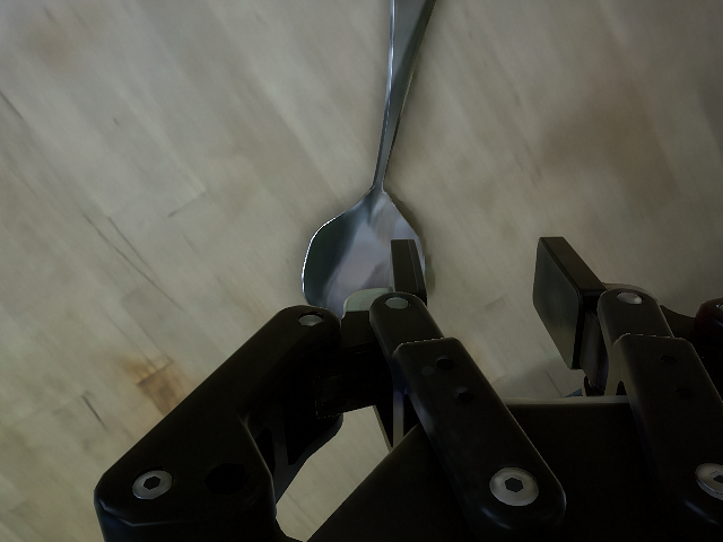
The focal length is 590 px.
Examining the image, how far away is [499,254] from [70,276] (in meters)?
0.207

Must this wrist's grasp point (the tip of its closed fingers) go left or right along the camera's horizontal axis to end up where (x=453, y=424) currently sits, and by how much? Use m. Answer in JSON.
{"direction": "left", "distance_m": 0.020}

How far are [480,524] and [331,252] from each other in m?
0.206

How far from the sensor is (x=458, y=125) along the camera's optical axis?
267mm

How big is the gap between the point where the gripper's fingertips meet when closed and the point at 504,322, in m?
0.142

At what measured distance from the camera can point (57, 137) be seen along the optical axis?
25.8 centimetres

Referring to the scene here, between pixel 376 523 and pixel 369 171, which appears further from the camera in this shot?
pixel 369 171

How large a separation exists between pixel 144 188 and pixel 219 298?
6.3 centimetres

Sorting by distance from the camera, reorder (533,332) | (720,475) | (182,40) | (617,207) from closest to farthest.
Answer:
(720,475) → (182,40) → (617,207) → (533,332)

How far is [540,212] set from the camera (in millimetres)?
284

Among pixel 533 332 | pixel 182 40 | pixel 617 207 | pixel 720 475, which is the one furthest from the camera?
pixel 533 332

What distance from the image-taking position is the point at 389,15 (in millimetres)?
249

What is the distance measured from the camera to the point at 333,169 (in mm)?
271

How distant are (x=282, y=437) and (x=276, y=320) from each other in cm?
2.3

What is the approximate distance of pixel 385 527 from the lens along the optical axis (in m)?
0.074

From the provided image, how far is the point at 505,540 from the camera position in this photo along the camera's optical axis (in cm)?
6.8

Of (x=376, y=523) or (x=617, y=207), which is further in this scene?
(x=617, y=207)

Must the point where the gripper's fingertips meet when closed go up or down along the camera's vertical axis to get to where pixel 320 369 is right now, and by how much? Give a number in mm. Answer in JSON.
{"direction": "down", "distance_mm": 21}

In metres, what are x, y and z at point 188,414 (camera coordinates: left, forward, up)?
(0.027, 0.092, -0.022)

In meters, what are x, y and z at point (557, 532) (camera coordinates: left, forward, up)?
(-0.023, 0.070, -0.031)

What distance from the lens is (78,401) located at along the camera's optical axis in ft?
1.001

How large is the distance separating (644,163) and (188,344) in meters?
0.239

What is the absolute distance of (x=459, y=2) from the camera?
24.9 centimetres

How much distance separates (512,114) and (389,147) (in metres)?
0.058

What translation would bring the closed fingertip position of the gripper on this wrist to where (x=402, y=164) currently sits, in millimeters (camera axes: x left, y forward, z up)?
(13, 101, 48)

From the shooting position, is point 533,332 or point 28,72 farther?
point 533,332

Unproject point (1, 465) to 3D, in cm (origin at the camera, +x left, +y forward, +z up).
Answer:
(19.3, 31.6, -10.4)
